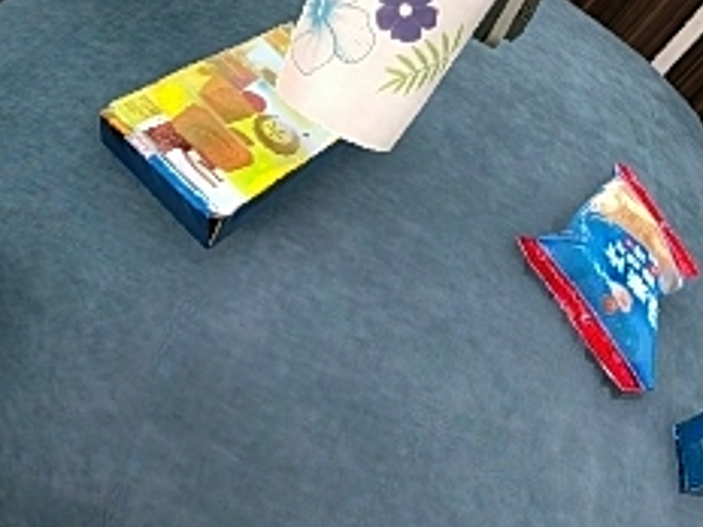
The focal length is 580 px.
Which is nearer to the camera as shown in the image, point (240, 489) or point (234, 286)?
point (240, 489)

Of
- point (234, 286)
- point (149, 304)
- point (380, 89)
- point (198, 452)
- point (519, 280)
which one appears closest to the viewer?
point (380, 89)

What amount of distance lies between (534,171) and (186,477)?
34.6 centimetres

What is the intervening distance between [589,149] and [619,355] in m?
0.225

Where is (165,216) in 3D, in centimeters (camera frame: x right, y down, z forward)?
(-9.1, -2.3, 27.1)

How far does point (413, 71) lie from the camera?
19.2 centimetres

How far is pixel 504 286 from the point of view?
1.161 ft

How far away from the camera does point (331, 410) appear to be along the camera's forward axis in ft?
0.852

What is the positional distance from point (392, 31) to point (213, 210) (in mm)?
116

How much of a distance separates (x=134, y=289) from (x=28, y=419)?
77mm

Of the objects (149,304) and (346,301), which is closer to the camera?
(149,304)

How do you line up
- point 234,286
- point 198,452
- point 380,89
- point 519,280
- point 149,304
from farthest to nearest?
point 519,280 > point 234,286 > point 149,304 > point 198,452 > point 380,89

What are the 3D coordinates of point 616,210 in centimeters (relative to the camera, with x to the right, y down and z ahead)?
(19.9, -3.7, 40.0)

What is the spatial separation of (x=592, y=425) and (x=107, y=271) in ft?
0.958

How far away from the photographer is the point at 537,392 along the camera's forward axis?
32.3 centimetres

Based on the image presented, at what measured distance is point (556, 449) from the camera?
30.8 centimetres

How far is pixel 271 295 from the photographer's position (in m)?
0.276

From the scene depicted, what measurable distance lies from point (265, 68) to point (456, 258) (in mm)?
160

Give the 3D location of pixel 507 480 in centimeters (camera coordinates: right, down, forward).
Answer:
(8.5, 11.3, 28.3)

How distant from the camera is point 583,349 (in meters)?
0.360

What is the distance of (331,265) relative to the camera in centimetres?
30.2

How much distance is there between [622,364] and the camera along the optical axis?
355 millimetres

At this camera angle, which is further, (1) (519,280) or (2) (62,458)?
(1) (519,280)
